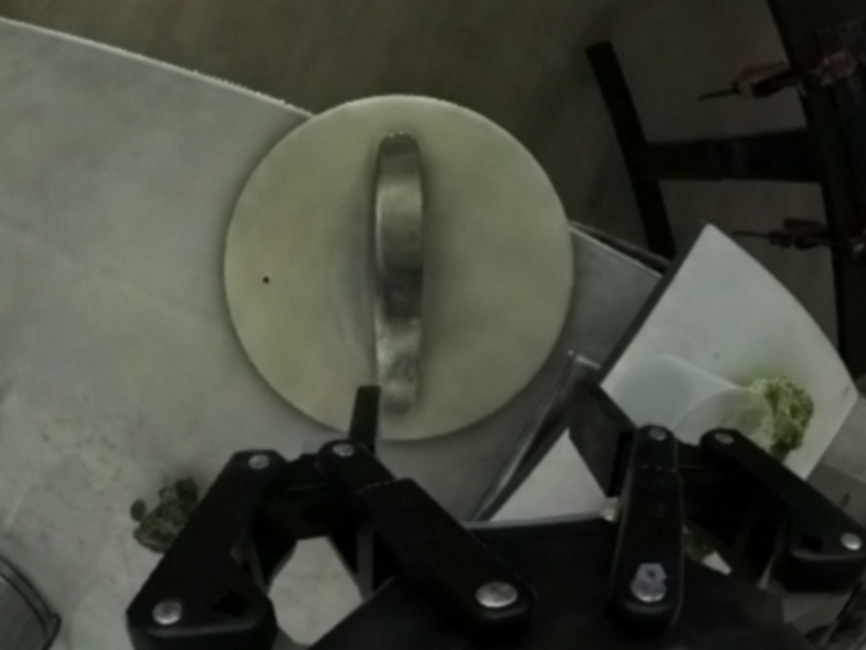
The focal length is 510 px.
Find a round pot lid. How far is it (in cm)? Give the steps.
Pixel: (440, 271)
Opposite edges: (224, 267), (572, 267)
Span in pixels = 572 − 224 = 348 px
Actual span ≈ 20.0 cm
Distance = focal length × actual span / span in pixels = 510 × 20.0 / 348 = 29.3 cm
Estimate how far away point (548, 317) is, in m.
0.29
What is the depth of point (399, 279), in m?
0.25
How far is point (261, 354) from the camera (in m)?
0.29
